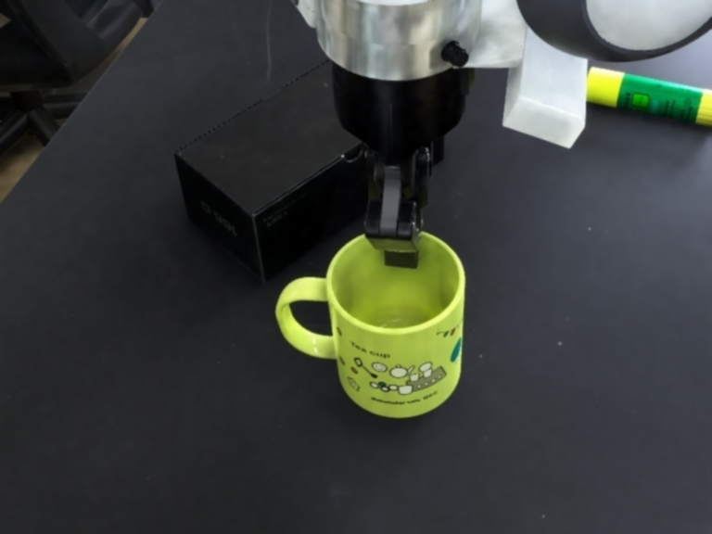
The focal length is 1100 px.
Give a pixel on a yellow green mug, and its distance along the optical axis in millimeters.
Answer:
[418, 359], 677 millimeters

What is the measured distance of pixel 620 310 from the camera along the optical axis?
0.83m

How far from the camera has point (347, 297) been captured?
72.4 cm

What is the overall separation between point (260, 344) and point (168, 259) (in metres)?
0.12

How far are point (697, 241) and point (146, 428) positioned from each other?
0.45 m

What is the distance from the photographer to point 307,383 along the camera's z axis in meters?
0.80

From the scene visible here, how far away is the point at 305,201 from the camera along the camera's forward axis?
83.6cm

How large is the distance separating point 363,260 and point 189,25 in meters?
0.47

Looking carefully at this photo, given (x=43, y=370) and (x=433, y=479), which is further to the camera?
(x=43, y=370)

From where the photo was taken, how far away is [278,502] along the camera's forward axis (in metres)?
0.73

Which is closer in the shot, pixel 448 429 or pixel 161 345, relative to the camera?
pixel 448 429

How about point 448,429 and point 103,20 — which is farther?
point 103,20

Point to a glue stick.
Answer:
[665, 96]

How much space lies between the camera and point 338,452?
755 mm

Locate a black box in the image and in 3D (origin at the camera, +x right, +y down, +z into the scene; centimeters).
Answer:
[270,162], at (-6.5, -7.9, 83.9)

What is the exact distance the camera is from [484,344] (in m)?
0.81

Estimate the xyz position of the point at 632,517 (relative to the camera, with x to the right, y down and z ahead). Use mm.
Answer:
(179, 162, 713)

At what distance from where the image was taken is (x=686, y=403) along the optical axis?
0.77 metres

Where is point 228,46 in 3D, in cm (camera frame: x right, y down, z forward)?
(-12.3, -21.2, 106.1)

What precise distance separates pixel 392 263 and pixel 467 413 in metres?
0.13
